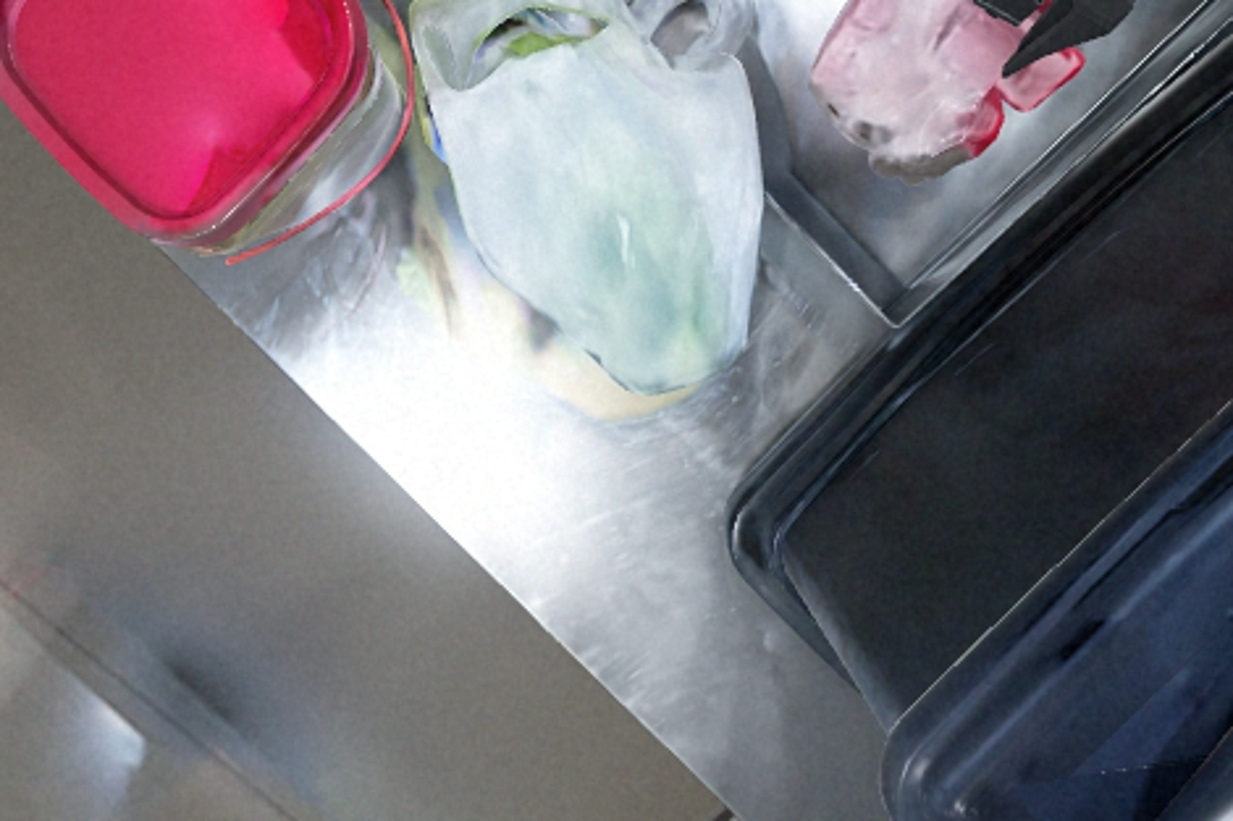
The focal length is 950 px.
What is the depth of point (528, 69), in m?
0.553
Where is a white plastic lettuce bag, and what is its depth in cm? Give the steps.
Position in the image: (654, 255)
Endpoints: (448, 164), (760, 150)
Span in the image = √((760 − 448)² + (164 − 150)²) = 312 px
Actual span ≈ 20.6 cm
Distance from the camera = focal length × actual span / span in the image = 950 × 20.6 / 312 = 62.7 cm
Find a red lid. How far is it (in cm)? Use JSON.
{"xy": [190, 124], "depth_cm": 49.1}
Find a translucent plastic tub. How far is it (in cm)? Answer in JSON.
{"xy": [363, 129], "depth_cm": 54.9}
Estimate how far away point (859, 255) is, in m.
0.692
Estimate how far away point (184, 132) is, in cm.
49.2
